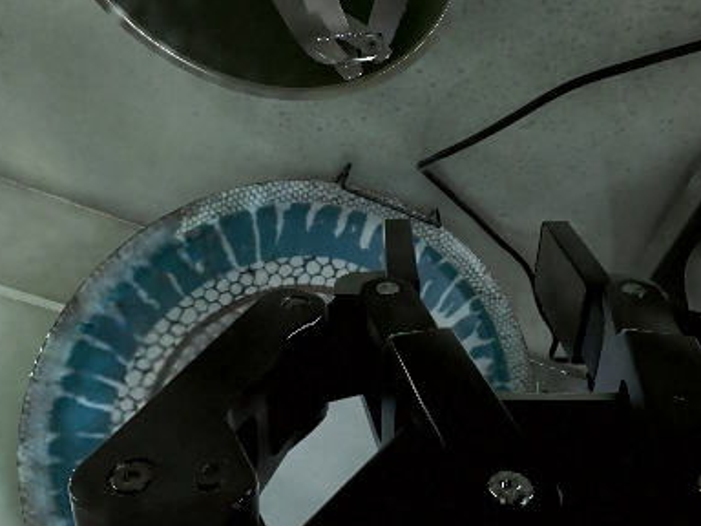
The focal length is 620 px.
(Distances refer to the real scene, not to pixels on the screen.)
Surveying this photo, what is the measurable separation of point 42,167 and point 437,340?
566mm

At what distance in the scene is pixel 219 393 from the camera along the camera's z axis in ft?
0.317

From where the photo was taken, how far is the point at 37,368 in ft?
1.564

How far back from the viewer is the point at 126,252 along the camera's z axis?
48.8 centimetres

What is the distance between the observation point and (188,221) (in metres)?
0.498

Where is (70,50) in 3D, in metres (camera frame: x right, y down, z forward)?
(-0.199, -0.152, 0.446)

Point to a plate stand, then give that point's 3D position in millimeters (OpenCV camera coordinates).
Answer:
[347, 170], at (-2, -73, 493)

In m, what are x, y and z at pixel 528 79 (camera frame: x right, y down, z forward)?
(0.118, -0.121, 0.406)

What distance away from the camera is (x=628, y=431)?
0.092 metres

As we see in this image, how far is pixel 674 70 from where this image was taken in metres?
0.383

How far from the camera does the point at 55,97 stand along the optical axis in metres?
0.491

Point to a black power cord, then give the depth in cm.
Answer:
(585, 79), 35.2 cm

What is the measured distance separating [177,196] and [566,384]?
20.19 inches

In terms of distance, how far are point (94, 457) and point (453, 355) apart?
0.175ft

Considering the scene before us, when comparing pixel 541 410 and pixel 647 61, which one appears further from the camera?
pixel 647 61

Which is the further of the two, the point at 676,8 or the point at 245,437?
the point at 676,8

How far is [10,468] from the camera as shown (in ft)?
1.716

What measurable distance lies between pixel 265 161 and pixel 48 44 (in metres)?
0.177

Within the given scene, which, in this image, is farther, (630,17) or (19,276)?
(19,276)
